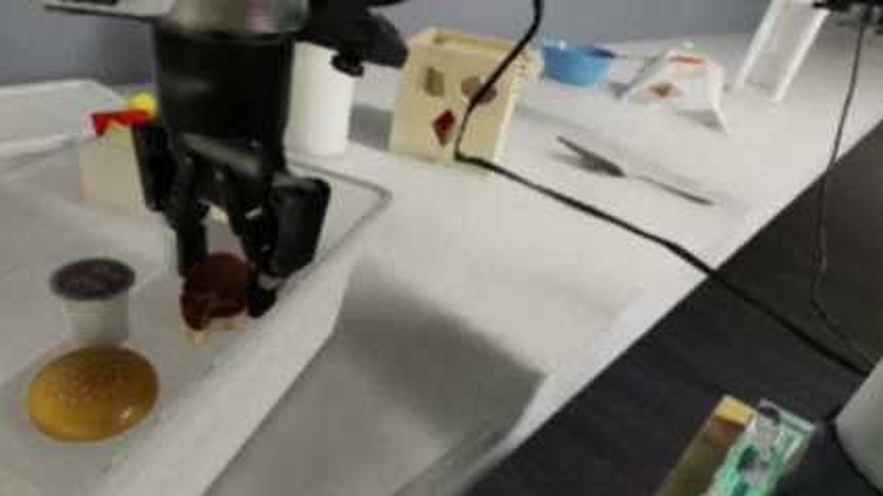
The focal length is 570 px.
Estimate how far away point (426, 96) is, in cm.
71.5
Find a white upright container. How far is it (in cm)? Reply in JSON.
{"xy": [767, 67], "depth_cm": 145.6}
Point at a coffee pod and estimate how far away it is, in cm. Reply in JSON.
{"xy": [92, 291], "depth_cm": 35.0}
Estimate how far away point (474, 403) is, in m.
0.388
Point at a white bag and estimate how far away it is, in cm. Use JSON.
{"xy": [688, 75], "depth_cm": 114.9}
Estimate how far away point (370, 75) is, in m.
1.114
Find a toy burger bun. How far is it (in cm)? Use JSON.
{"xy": [98, 393], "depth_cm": 32.1}
